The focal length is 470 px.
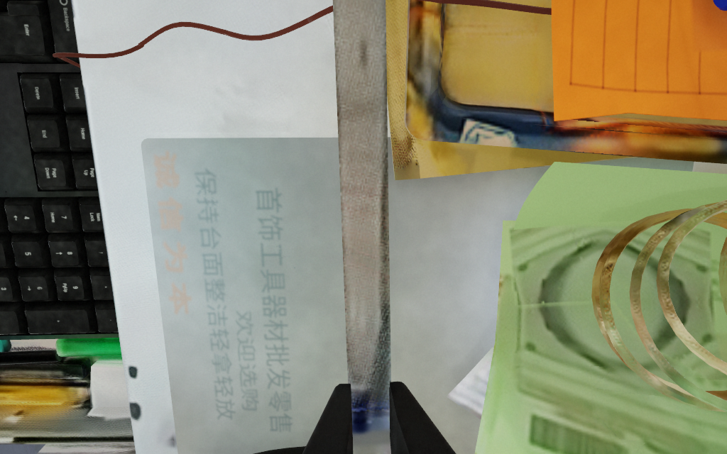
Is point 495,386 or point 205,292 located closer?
point 495,386

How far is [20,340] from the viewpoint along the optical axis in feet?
0.96

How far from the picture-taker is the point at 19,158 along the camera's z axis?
0.24 metres

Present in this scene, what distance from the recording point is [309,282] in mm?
201

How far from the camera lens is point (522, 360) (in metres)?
0.16

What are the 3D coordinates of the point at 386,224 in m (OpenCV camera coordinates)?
(0.005, -0.001, 0.097)

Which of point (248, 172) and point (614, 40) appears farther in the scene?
point (248, 172)

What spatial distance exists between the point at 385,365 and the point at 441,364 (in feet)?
0.38

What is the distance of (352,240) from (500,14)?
0.07m

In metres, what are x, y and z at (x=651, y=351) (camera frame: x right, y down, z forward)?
(0.091, 0.039, 0.148)

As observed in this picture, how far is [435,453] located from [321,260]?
130mm

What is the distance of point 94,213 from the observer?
0.24 metres

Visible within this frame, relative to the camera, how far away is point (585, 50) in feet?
0.40

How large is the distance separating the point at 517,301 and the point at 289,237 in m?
0.09

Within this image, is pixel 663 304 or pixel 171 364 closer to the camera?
pixel 663 304

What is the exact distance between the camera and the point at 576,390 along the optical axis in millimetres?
157

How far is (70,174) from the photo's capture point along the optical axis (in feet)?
0.79
